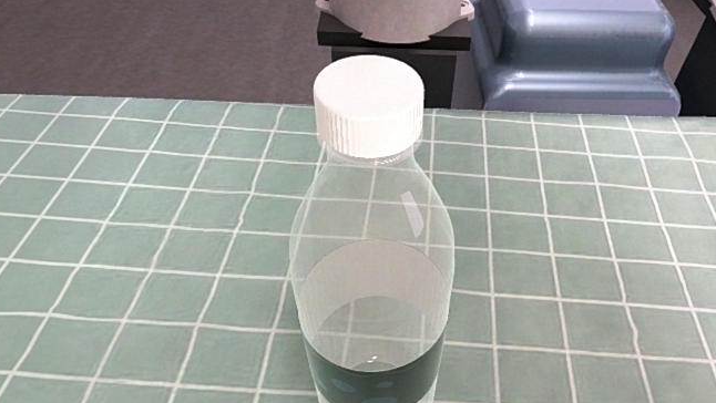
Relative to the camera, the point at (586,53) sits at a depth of 0.593 m.
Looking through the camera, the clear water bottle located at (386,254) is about 0.159 m away.
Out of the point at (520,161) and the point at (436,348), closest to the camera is the point at (436,348).
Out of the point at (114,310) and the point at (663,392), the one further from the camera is the point at (114,310).
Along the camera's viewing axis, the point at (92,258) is 0.387 m out.
